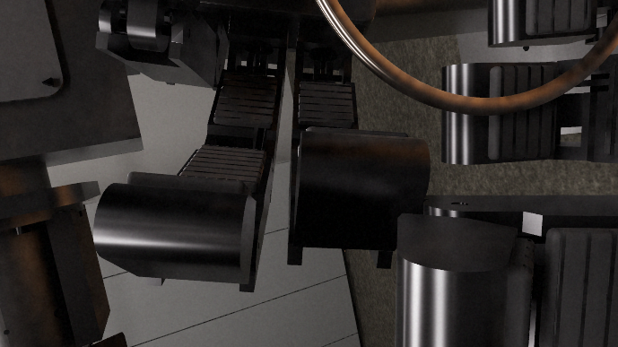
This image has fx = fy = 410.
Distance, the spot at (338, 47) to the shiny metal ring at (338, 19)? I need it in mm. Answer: 97 millimeters
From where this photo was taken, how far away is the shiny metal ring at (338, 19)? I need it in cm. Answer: 7.9 centimeters
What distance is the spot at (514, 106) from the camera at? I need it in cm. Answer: 8.6 centimeters
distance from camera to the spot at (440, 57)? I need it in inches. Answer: 59.9 inches
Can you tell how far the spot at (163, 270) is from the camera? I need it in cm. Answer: 7.6 centimeters
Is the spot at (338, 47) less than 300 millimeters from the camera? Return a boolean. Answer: true
